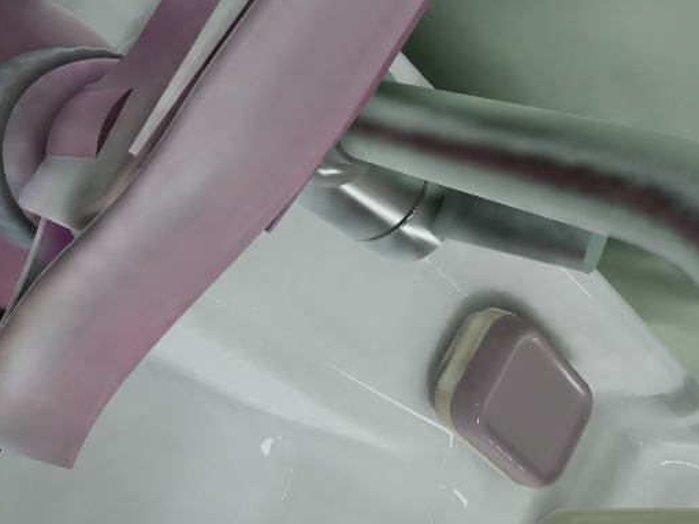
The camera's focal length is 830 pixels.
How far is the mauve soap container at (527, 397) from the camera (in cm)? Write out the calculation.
Real size ≈ 6.9 cm
Endpoints: (492, 462), (555, 347)
Apparent size = √((555 - 492)² + (462 - 347)²) = 131 px
Distance from the camera = focal length · real size / apparent size = 830 · 6.9 / 131 = 43.7 cm
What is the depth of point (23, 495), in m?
0.442
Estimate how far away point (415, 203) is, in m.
0.286
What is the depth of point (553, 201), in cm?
16.7
